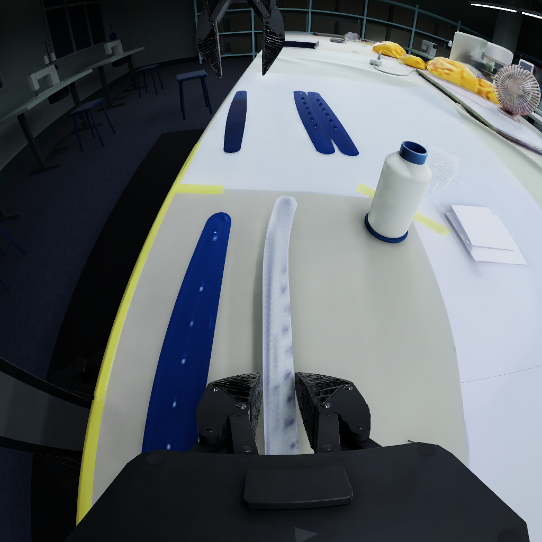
**Question:** is the blue strap @ (192, 327) behind the small desk fan @ (518, 93) depth-wise
Write 1 for yes and 0 for no.
**Answer:** 0

**Question:** Roughly how much farther back than point (207, 248) is point (81, 405)? Report lengths in mm.
**Answer:** Roughly 152 mm

**Question:** If you measured from the camera, would point (463, 72) or the white thread spool @ (389, 198) be closer?
**Answer:** The white thread spool @ (389, 198)

